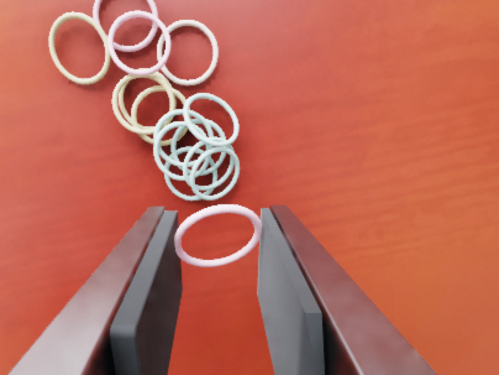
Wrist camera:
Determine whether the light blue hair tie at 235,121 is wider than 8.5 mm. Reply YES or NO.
YES.
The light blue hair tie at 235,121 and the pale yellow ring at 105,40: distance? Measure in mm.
I get 49 mm.
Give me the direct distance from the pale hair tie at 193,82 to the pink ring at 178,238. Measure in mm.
Approximately 65 mm.
